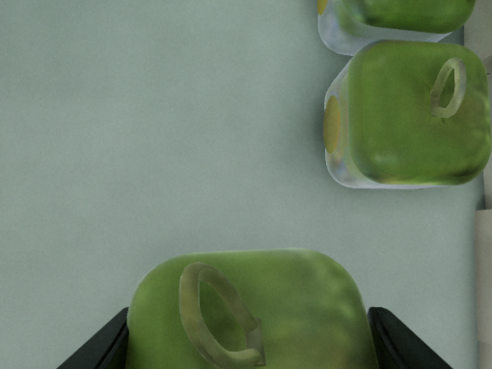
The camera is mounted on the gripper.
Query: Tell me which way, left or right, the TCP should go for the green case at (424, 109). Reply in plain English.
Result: The answer is right.
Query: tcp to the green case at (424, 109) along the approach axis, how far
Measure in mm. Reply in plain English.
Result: 64 mm forward.
